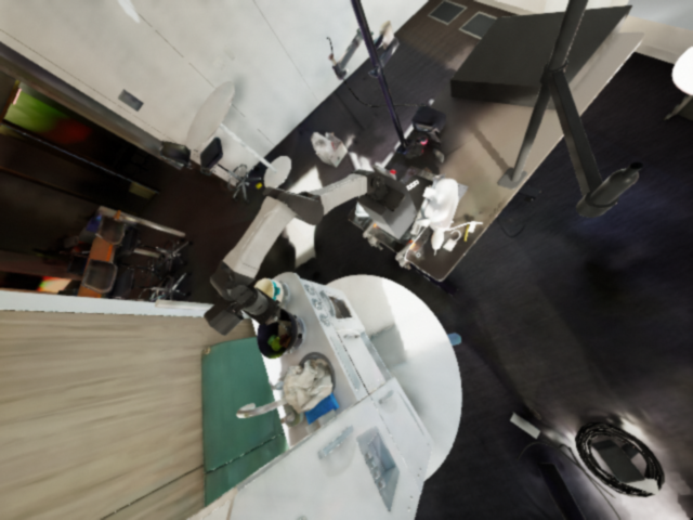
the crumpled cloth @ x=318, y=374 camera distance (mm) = 685
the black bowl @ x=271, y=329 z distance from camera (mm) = 783
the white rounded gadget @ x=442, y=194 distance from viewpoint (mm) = 783
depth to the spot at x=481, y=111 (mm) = 943
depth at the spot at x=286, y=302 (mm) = 826
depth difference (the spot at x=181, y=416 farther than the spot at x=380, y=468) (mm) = 796
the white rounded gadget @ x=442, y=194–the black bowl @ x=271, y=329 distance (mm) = 841
